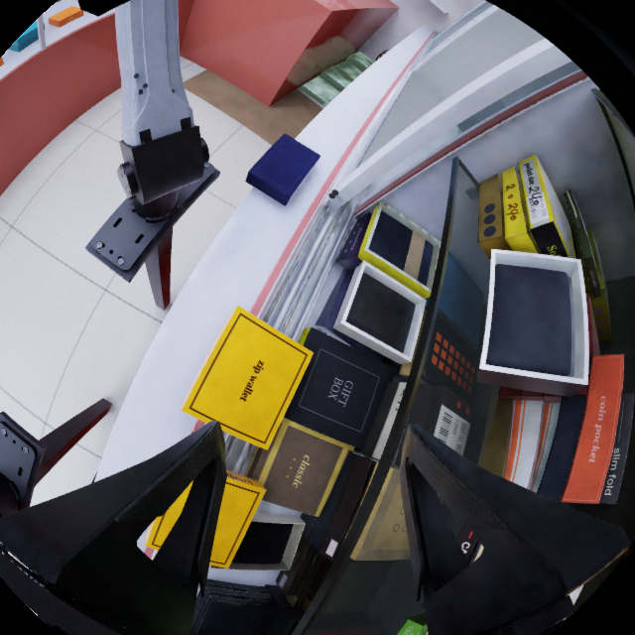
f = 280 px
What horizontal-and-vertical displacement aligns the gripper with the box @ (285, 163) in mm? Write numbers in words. Forty-nine millimetres to the left, then one hundred fifty-nine millimetres up
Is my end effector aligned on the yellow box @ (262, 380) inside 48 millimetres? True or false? False
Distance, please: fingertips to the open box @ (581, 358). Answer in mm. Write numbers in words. Two hundred thirty-one millimetres
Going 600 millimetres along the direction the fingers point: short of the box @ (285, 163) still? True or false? False
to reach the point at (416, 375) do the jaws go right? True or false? True
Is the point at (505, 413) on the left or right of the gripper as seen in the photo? Right
